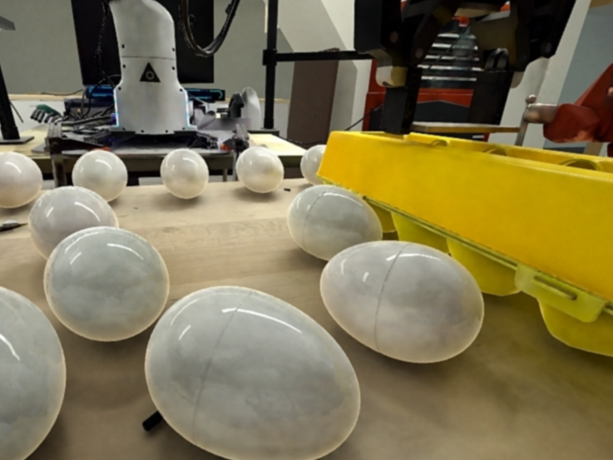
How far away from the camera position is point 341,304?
138 mm

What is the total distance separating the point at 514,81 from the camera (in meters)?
0.253

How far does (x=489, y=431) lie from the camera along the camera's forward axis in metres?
0.119

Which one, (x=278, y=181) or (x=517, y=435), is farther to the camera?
(x=278, y=181)

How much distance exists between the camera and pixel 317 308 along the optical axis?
0.175 meters

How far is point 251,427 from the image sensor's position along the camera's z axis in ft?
0.255

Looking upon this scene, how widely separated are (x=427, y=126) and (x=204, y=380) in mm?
190

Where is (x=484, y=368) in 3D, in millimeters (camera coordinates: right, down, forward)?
(68, 54, 147)

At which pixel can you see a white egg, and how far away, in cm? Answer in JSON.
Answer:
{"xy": [394, 299], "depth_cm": 12.4}

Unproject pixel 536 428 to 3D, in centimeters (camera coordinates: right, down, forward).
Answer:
(7.2, 6.4, 12.2)

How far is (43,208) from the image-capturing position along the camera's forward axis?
0.167m

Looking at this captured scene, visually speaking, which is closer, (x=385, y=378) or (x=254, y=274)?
(x=385, y=378)

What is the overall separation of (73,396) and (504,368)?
16.0 cm

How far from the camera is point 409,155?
22.5 centimetres

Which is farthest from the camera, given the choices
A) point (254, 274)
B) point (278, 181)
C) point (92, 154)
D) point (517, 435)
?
point (278, 181)

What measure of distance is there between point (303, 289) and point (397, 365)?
65 millimetres

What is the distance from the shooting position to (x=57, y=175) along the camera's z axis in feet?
1.893

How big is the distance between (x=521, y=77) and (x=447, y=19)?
0.261 feet
